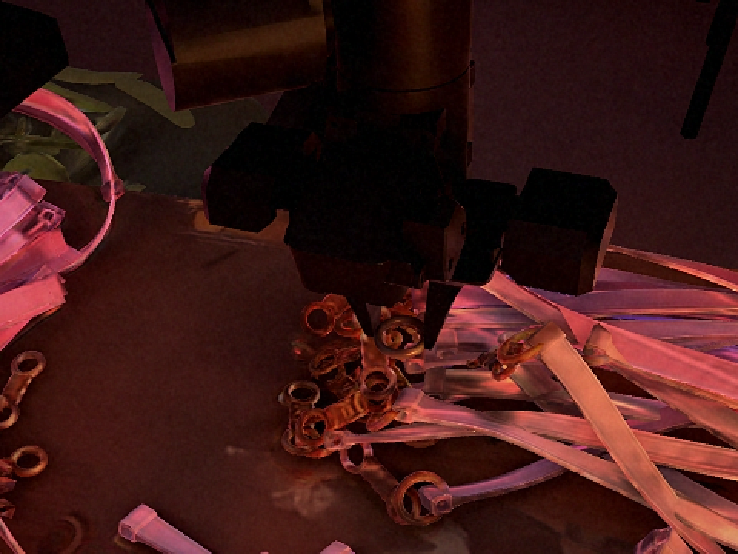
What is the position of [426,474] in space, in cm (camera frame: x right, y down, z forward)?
(2.9, 9.8, 53.0)

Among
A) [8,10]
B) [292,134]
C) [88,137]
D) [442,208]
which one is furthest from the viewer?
[88,137]

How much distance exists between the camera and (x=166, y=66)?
40.5 cm

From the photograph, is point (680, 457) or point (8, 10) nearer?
point (8, 10)

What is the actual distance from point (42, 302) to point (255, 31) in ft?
1.046

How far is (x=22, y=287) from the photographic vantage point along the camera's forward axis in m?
0.642

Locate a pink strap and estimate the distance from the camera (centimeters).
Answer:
[68,113], 70.7 centimeters

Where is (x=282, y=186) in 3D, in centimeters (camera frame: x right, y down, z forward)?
(-4.1, -4.2, 49.7)

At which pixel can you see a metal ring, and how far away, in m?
[394,354], 0.538 m

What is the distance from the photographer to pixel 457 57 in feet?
1.422

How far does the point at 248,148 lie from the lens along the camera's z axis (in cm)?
50.9

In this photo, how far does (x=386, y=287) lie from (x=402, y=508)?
0.502ft

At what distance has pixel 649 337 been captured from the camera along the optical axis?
21.06 inches

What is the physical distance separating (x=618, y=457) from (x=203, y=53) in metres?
0.278

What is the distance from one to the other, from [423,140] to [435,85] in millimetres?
23

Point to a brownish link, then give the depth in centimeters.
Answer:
(22, 382), 62.1 centimeters

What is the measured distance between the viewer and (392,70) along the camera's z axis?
1.398 feet

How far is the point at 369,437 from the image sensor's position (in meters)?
0.551

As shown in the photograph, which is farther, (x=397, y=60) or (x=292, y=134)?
(x=292, y=134)

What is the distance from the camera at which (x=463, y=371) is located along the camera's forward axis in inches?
23.25
